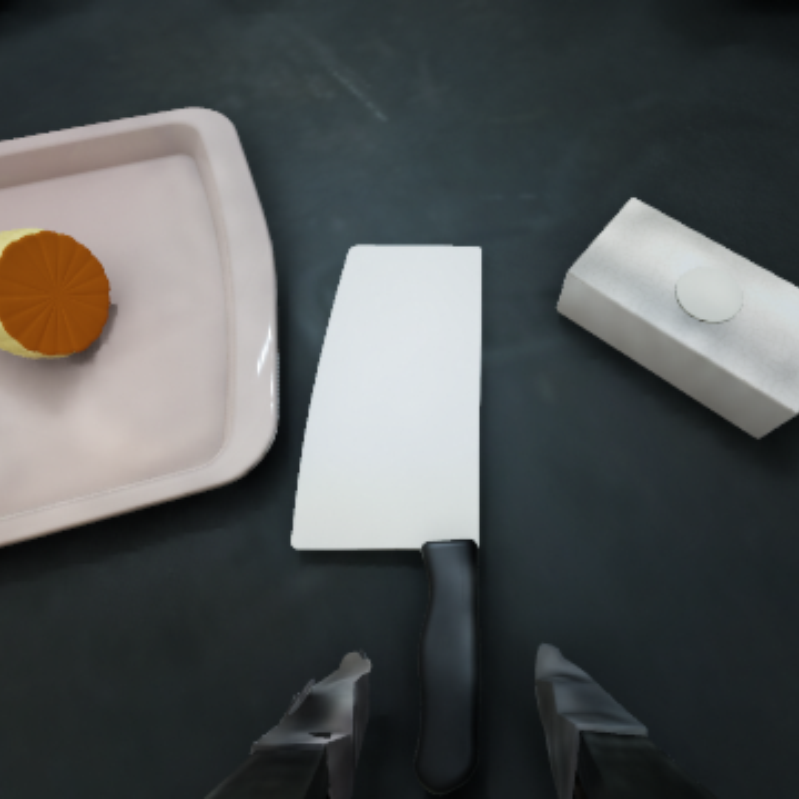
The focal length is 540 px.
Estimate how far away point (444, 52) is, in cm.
23.0
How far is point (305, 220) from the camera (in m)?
0.197
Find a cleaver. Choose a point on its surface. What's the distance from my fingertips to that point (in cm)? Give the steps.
Where the fingertips would meet: at (451, 658), depth ≈ 12.4 cm
Cleaver: at (387, 491), depth ≈ 15.1 cm
Ahead = object depth - fingertip depth = 15.1 - 12.4 = 2.7 cm
Right of the fingertips ≈ -1.8 cm
Down from the fingertips ≈ -3.4 cm
Total distance = √(ahead² + right² + down²) = √(2.7² + (-1.8)² + (-3.4)²) = 4.7 cm
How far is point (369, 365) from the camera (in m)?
0.169
